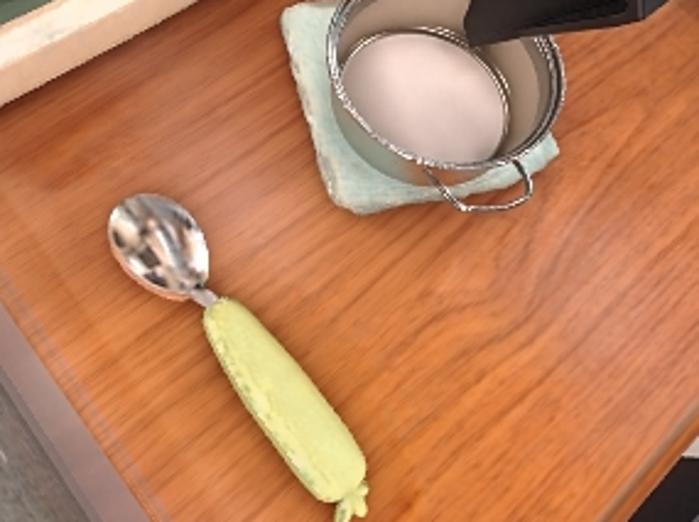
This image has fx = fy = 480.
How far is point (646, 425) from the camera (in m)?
0.204
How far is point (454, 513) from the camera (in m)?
0.187
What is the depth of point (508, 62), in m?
0.223
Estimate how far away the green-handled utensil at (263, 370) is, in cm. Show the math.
Actual span ≈ 14.7 cm
Edges: (122, 201), (365, 493)
Apparent span = √((365 - 122)² + (493 - 201)²) = 380 px
Depth = focal length × actual span / apparent span = 480 × 14.7 / 380 = 18.6 cm
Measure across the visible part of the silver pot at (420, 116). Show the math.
Actual span ≈ 9.9 cm
Edges: (332, 17), (544, 136)
Apparent span = √((544 - 332)² + (136 - 17)²) = 243 px
